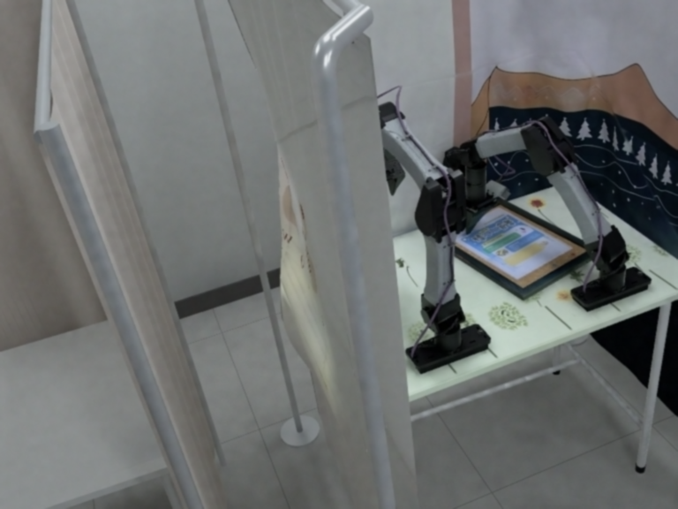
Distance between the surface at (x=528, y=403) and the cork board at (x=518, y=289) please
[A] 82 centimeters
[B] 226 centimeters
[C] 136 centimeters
A
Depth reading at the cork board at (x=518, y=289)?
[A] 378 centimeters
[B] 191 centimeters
B
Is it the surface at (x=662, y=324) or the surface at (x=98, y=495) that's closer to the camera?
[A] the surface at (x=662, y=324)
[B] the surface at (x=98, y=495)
B
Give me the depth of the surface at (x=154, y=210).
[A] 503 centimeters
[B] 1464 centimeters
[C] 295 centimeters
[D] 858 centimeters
C
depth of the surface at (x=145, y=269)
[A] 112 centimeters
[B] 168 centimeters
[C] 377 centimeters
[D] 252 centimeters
B
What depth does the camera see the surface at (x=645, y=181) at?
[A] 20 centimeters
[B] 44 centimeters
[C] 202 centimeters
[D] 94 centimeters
C
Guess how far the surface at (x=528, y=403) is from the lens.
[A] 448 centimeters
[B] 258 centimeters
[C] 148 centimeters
B
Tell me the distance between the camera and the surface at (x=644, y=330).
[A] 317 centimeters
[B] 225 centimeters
B
